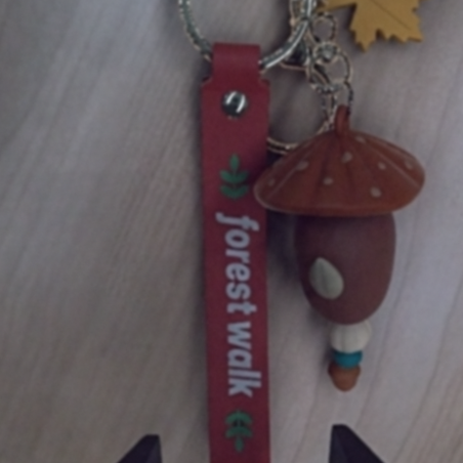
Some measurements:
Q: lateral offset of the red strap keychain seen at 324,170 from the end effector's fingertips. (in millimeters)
Right by 16 mm.

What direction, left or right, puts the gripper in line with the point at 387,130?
Right.

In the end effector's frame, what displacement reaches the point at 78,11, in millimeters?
Left by 39 mm, up by 84 mm, forward by 55 mm.

